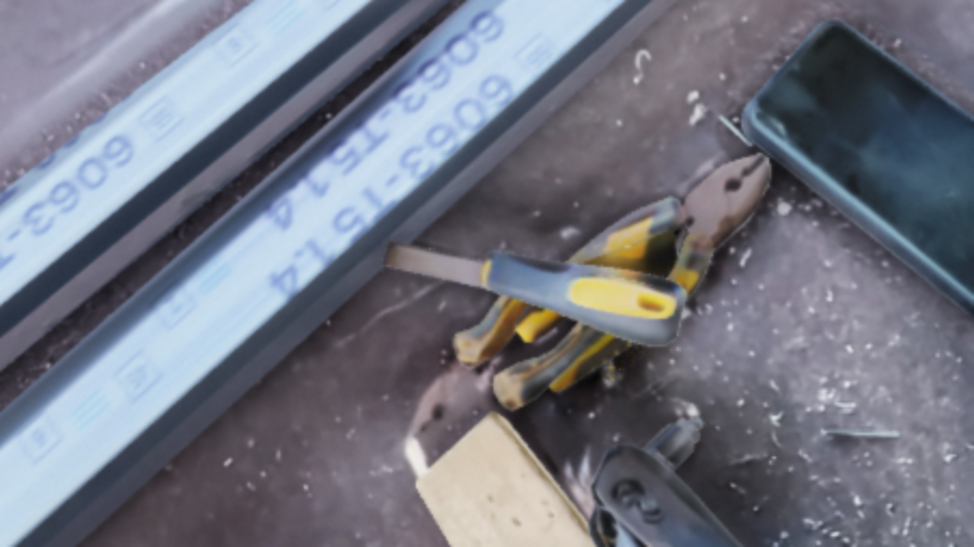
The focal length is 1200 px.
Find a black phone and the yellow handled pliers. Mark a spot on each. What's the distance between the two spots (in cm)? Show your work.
Black phone: at (837, 149), depth ~ 65.3 cm
Yellow handled pliers: at (722, 199), depth ~ 65.8 cm
Gap in the image plane ~ 6.6 cm
Depth gap = 65.8 - 65.3 = 0.5 cm
Total distance = sqrt(gap in the image plane**2 + depth gap**2) = sqrt(6.6**2 + 0.5**2) = 6.6 cm
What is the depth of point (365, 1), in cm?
66.9
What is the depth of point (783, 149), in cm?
65.9
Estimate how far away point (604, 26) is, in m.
0.663
